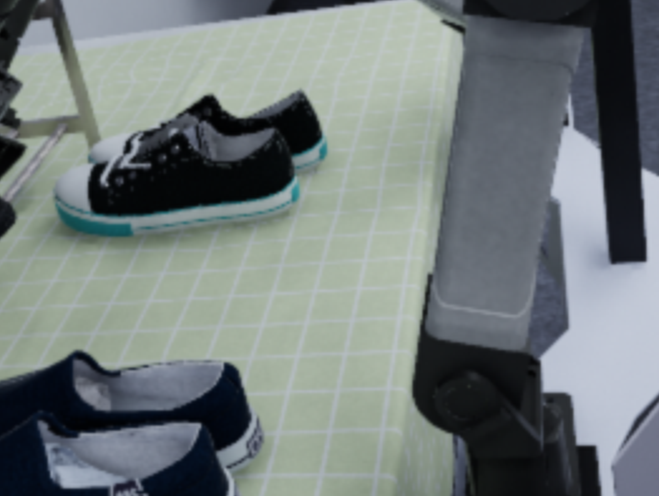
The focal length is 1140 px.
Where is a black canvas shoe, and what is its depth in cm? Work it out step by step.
Pixel: (194, 180)
Opposite edges: (55, 188), (291, 157)
Apparent size = sqrt((291 - 55)^2 + (188 - 157)^2) = 238 px
Actual size ≈ 25.7 cm
Depth = focal length * actual size / apparent size = 1140 * 25.7 / 238 = 123.1 cm
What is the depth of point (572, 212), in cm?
104.9
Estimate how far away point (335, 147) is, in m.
1.278
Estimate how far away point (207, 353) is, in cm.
96.6
